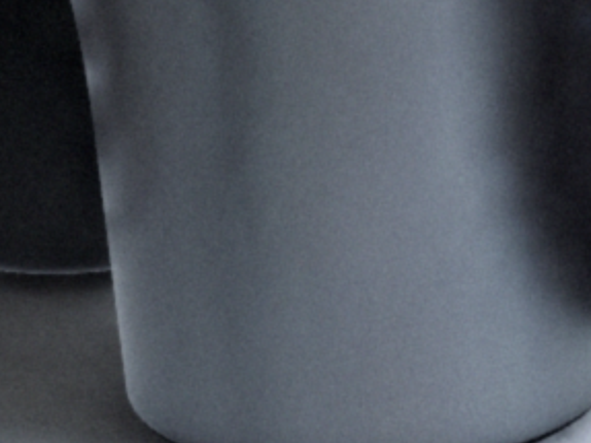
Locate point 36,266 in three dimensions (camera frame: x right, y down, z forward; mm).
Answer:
(-85, 15, 927)

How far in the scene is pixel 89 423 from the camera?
2.689 ft

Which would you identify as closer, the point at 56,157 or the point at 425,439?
the point at 425,439

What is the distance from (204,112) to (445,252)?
0.243 ft

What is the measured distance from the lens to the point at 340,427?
763mm

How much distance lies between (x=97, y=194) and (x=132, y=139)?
15.0 centimetres

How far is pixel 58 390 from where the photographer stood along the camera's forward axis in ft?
2.770

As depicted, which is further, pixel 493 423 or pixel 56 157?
pixel 56 157

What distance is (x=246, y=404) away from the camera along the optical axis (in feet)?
2.524

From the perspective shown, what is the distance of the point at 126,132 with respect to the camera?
0.767 metres

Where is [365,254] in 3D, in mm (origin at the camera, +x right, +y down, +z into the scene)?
(19, 9, 744)

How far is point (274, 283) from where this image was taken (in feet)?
2.465

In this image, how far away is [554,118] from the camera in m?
0.753

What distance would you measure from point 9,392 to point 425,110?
184 millimetres

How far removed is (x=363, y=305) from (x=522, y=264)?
0.150 feet

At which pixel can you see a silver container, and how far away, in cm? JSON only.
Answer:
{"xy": [349, 194], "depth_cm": 73.8}

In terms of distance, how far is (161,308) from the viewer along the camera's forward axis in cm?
77.8
